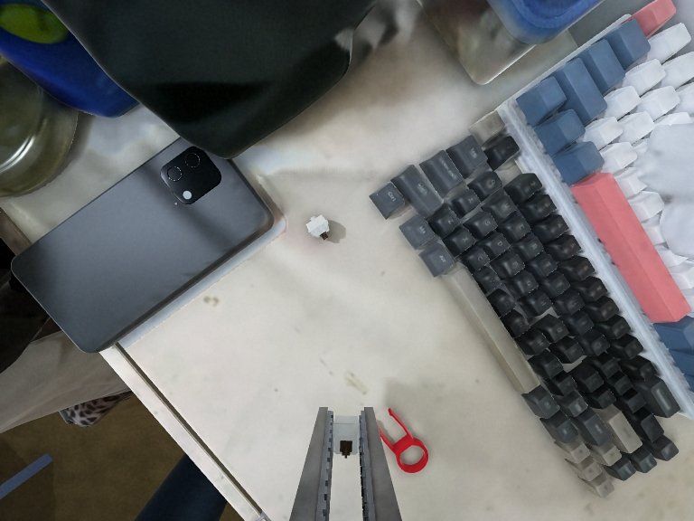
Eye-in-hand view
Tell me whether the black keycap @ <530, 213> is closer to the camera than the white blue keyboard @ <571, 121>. No
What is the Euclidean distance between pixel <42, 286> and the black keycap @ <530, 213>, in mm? About 353 mm.
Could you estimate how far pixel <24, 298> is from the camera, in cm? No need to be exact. About 16 cm.
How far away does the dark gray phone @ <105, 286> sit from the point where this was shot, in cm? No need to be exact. Looks like 14 cm.
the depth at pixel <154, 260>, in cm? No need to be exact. 14 cm or so.
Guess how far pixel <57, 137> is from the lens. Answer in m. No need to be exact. Depth: 0.14 m.
